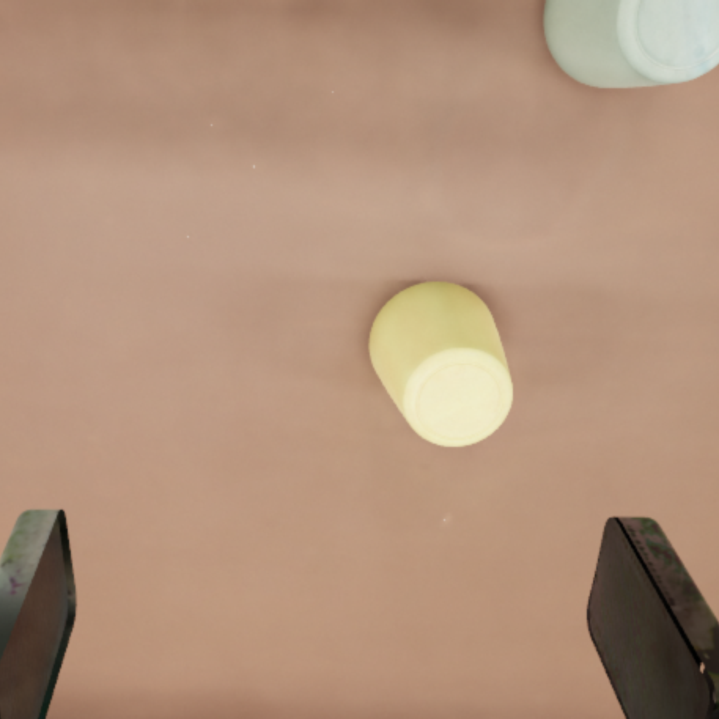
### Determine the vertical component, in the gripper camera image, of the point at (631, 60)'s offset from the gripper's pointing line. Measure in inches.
Up 1.6 inches.

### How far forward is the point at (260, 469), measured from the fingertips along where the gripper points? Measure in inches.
14.0 inches.

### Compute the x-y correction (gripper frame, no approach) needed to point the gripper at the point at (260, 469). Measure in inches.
Left 0.9 inches, then down 8.4 inches.

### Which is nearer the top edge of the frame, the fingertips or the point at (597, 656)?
The fingertips.

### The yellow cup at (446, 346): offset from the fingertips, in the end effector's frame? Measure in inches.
Right 2.9 inches, then down 3.8 inches, then forward 11.2 inches.

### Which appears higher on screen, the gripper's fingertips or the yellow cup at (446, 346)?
The yellow cup at (446, 346).

